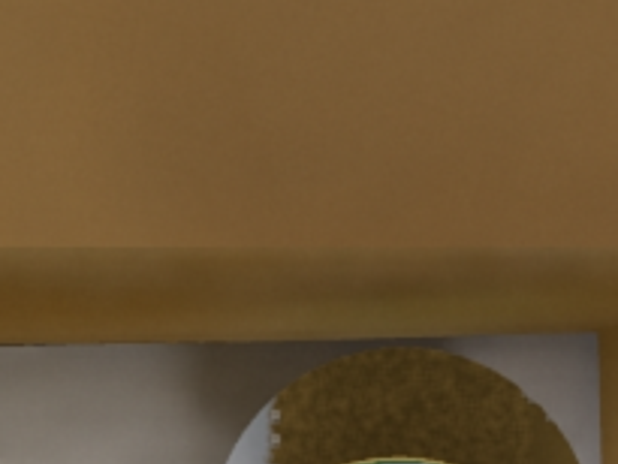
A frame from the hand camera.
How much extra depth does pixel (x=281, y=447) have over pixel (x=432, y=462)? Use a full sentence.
The depth of pixel (x=281, y=447) exceeds that of pixel (x=432, y=462) by 3.3 cm.
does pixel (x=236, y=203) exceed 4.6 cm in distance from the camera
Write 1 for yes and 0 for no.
1
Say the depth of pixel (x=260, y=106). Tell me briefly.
Looking through the camera, pixel (x=260, y=106) is about 8.0 cm away.
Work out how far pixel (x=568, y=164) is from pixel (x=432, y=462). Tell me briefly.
The Euclidean distance from pixel (x=568, y=164) to pixel (x=432, y=462) measures 5.6 cm.
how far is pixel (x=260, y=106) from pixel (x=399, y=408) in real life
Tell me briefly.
distance from pixel (x=399, y=408) to pixel (x=260, y=106) is roughly 9.2 cm
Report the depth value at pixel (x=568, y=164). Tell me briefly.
The distance between the lens and pixel (x=568, y=164) is 8.7 cm.
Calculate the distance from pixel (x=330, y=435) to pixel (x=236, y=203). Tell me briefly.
Straight-line distance, pixel (x=330, y=435) to pixel (x=236, y=203): 7.7 cm.
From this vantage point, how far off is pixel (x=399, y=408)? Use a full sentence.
From the viewpoint of this photo, pixel (x=399, y=408) is 16.7 cm away.
